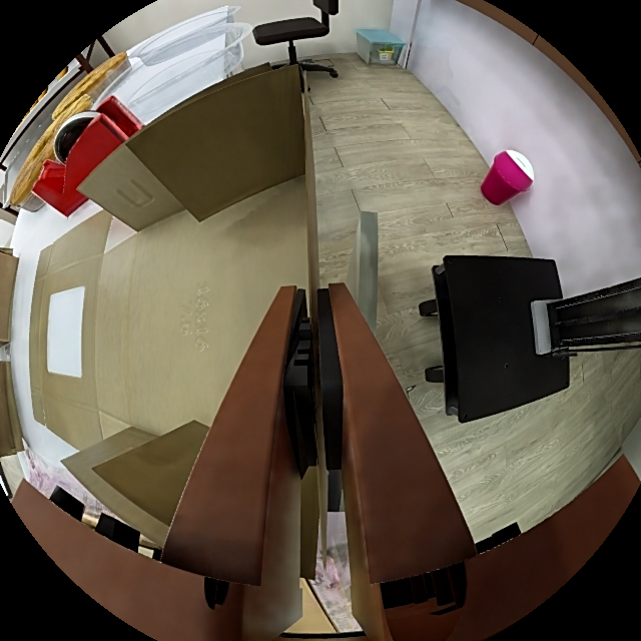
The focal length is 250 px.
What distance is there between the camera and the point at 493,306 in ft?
1.944

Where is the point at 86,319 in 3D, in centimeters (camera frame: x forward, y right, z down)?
(17.8, -24.5, -0.1)

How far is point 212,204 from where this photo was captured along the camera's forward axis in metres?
0.118

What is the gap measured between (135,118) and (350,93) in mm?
1681

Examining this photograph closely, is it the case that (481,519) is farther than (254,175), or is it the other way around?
(481,519)

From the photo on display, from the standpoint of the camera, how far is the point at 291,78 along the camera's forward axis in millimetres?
62

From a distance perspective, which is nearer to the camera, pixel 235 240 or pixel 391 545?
pixel 391 545

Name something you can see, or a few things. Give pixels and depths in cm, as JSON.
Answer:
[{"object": "black office chair", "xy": [301, 81], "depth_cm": 109.9}, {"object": "pink bin", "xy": [490, 184], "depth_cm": 94.1}]

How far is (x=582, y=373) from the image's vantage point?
2.936ft

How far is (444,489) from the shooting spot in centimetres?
1.7

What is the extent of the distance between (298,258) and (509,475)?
59.67 inches

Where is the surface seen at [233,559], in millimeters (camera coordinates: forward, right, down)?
(12, -7, 19)

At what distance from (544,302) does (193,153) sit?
3.025 ft

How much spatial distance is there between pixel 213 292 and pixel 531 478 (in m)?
1.722

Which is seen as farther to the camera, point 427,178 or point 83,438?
point 427,178

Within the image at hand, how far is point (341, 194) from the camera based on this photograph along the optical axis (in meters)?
1.064

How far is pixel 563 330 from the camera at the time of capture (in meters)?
0.500

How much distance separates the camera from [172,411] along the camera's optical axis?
5.29 inches
